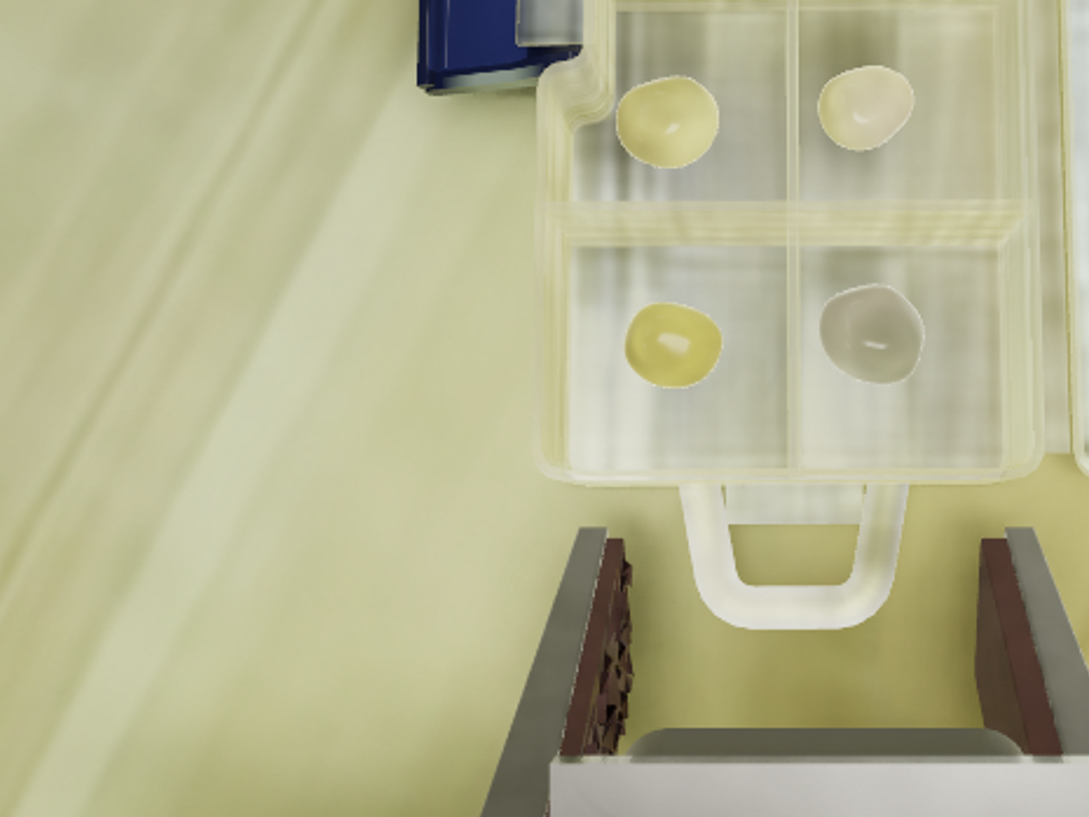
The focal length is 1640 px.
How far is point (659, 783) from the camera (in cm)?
7.8
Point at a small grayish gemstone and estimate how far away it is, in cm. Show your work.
Location: (877, 326)
Edges: (820, 333), (924, 333)
Size in pixels = 924 - 820 = 104 px
Actual size ≈ 1.4 cm
Depth = focal length · actual size / size in pixels = 1640 · 1.4 / 104 = 22.1 cm
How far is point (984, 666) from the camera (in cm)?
19.0
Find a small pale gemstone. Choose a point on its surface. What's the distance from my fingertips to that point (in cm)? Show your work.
Where the fingertips would meet: pixel (806, 606), depth ≈ 19.8 cm
Small pale gemstone: pixel (870, 115), depth ≈ 22.5 cm
Ahead = object depth - fingertip depth = 22.5 - 19.8 = 2.7 cm
Right of the fingertips ≈ 0.9 cm
Down from the fingertips ≈ -6.2 cm
Total distance = √(ahead² + right² + down²) = √(2.7² + 0.9² + (-6.2)²) = 6.8 cm
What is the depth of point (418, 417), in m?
0.228
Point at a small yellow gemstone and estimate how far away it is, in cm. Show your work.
Location: (689, 342)
Edges: (630, 324), (714, 366)
Size in pixels = √((714 - 630)² + (366 - 324)²) = 94 px
Actual size ≈ 1.3 cm
Depth = focal length · actual size / size in pixels = 1640 · 1.3 / 94 = 22.7 cm
